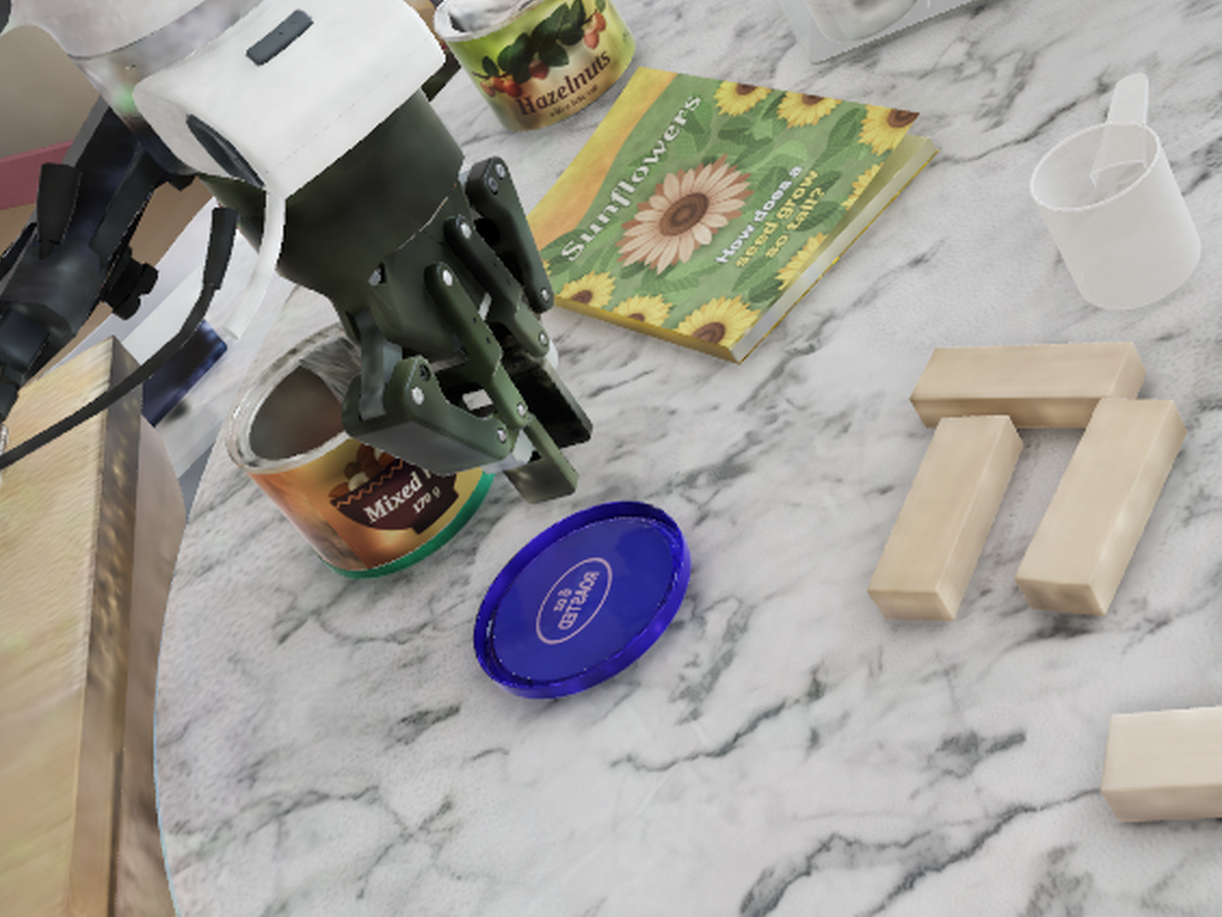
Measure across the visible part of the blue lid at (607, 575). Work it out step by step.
True size: about 8.7 cm
Edge pixels: (498, 685), (669, 514)
Size in pixels = sqrt((669 - 498)^2 + (685 - 514)^2) = 242 px
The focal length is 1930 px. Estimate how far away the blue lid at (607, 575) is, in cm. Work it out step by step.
Distance = focal length * true size / size in pixels = 1930 * 8.7 / 242 = 69.4 cm
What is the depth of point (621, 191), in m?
0.869
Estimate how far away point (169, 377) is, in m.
1.596
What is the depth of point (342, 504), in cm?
74.1
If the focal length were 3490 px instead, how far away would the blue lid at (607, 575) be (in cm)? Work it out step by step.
Distance = focal length * true size / size in pixels = 3490 * 8.7 / 242 = 125.5 cm
